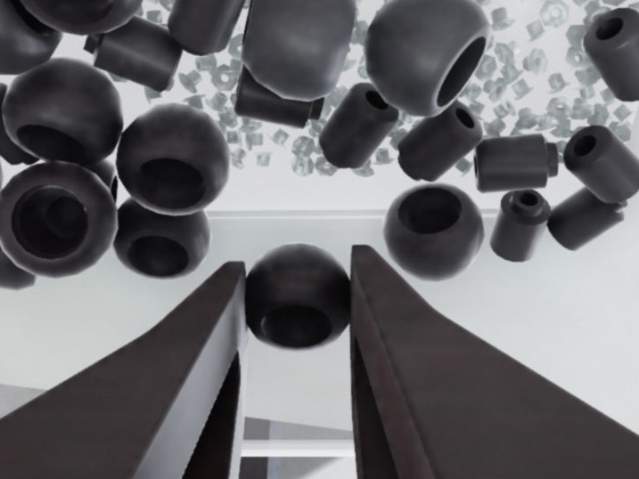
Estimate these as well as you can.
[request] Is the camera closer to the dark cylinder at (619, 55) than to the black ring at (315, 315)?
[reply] yes
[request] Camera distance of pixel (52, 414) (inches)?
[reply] 2.8
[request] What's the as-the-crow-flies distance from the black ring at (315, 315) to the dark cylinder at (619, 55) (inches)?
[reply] 2.4
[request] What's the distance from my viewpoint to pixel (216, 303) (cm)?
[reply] 10.3
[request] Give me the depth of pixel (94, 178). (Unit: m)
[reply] 0.123
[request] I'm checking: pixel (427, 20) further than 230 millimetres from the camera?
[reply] no
